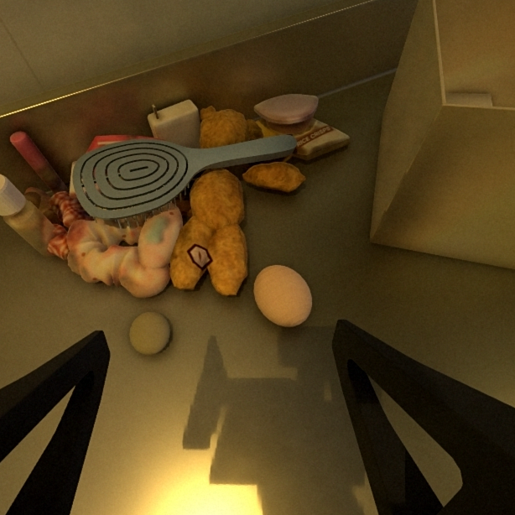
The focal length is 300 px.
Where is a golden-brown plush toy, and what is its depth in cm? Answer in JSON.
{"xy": [221, 253], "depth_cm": 27.8}
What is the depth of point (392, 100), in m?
0.334
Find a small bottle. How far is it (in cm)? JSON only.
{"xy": [39, 232], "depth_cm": 29.9}
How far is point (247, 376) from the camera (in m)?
0.250
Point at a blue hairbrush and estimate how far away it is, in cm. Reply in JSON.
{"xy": [135, 182], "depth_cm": 28.6}
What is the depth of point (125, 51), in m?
0.320
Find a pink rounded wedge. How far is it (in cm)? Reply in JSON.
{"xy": [286, 109], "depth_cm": 34.8}
